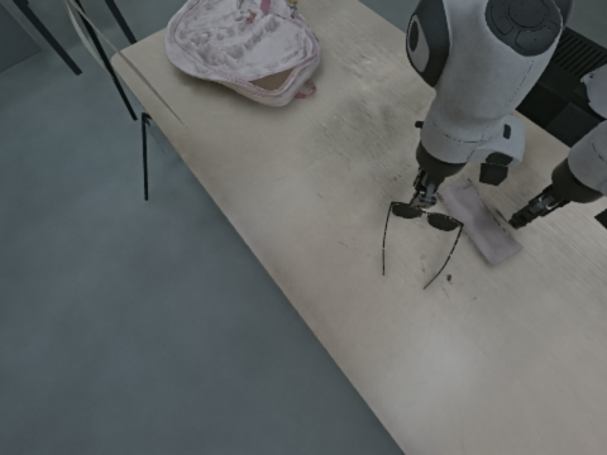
Work out how far the dark glasses seen at <435, 218> is from the camera's viewpoint.
Options: 0.661 m | 0.318 m | 0.074 m | 0.153 m
Answer:
0.661 m
Let me know the depth of the pink school bag seen at <264, 36>.
Options: 0.866 m | 0.584 m
Answer:
0.866 m
Which object has the greater depth, the grey pouch seen at <501, 243> or the spot at pixel <305, 132>?
Options: the grey pouch seen at <501, 243> | the spot at pixel <305, 132>
Answer:
the spot at pixel <305, 132>
Depth estimate for the spot at pixel <570, 327>, please.
Options: 0.600 m | 0.847 m | 0.425 m
Answer:
0.600 m
Please give distance of the grey pouch seen at <501, 243> from the spot at pixel <305, 132>.
Options: 4.400 m | 1.035 m | 2.134 m | 0.502 m
Answer:
0.502 m
what's the real distance the pink school bag seen at <264, 36> to the spot at pixel <476, 187>
Options: 1.438 m | 3.104 m | 6.699 m | 0.666 m
Answer:
0.666 m
